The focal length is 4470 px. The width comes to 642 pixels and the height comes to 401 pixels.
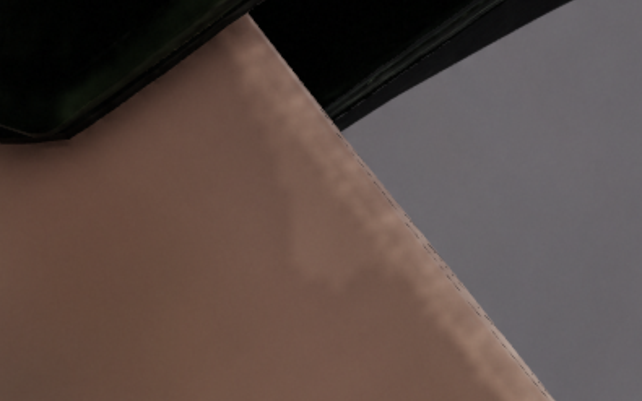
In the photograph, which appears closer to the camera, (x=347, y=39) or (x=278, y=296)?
(x=278, y=296)

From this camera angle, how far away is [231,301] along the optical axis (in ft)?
1.672

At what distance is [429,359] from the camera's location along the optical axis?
19.74 inches

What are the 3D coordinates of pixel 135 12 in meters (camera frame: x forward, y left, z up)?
(0.517, 0.021, 0.022)

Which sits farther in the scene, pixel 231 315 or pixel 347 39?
pixel 347 39

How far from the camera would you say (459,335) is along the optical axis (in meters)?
0.501

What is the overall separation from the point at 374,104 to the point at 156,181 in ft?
0.168

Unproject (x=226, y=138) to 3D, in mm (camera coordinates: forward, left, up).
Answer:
(515, 11, 7)

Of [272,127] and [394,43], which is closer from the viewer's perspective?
[272,127]

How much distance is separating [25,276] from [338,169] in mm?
39

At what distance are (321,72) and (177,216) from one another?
0.046 metres

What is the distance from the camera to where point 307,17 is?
55.6cm

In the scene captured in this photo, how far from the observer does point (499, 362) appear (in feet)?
1.639

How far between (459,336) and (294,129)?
32 mm

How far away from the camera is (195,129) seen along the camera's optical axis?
0.516 m

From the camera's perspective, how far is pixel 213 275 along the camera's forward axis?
0.511m

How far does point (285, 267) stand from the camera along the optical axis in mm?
509

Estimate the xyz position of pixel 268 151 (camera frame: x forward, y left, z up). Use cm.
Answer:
(51.3, 0.6, 0.6)

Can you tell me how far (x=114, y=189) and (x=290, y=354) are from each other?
3.0cm

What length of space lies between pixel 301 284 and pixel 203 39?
0.104 ft

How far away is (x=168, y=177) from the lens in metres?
0.516
